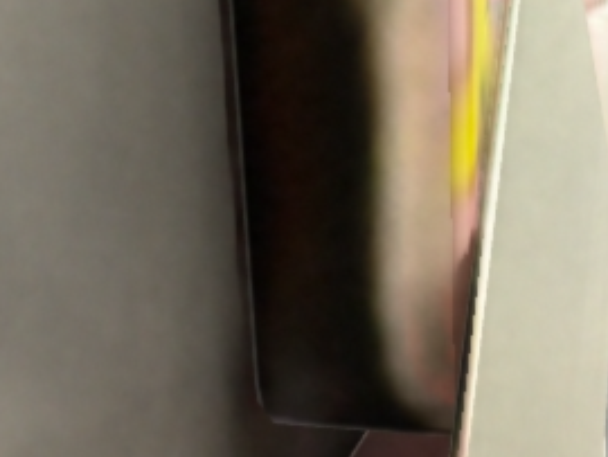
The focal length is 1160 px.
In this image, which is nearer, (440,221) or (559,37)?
(440,221)

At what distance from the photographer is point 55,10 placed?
5.67 inches

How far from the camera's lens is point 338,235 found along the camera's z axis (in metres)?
0.187

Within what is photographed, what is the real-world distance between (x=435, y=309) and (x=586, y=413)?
0.488 ft

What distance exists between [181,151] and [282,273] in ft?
0.095

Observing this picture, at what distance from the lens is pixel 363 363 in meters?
0.191

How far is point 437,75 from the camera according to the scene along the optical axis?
0.578ft

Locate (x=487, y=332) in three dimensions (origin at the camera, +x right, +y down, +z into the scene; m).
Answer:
(0.029, 0.016, 0.181)

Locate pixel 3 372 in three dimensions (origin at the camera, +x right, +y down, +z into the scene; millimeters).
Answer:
(-34, 17, 135)

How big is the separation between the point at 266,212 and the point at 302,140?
14 mm

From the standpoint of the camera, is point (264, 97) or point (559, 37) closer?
point (264, 97)

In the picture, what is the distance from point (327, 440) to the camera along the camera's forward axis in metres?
0.241

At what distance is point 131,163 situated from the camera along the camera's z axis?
162mm

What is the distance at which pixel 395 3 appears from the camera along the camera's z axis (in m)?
0.176

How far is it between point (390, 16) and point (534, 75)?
4.8 centimetres

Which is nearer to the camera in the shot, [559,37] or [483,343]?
[483,343]

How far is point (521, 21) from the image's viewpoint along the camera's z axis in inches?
7.86
